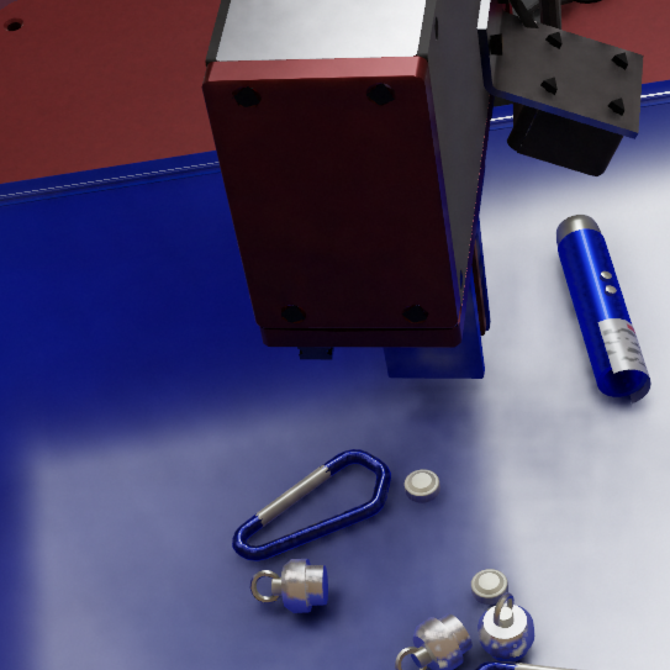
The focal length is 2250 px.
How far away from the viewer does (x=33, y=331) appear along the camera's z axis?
63.4cm

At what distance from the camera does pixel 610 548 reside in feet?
1.818

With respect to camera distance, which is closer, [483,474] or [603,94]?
[603,94]

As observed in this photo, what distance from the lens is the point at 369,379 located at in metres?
0.604

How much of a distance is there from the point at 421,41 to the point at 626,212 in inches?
8.70

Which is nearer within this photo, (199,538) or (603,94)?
(603,94)

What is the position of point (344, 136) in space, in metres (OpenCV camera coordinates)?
(0.002, -0.038, 0.430)

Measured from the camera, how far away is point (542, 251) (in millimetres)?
628

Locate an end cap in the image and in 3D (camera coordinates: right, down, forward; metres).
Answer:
(513,623), at (0.042, 0.068, 0.530)

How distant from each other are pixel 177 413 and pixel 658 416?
0.127m

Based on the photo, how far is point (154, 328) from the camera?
0.628 metres

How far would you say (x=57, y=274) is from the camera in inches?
25.53

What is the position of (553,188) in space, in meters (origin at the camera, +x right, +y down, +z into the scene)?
(0.062, -0.042, 0.645)

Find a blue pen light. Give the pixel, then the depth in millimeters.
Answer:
(579, 242), 610 millimeters

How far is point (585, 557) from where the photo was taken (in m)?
0.553

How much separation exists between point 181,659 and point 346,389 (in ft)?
0.307

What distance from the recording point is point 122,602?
56.2 centimetres

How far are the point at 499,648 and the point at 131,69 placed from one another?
84.2 cm
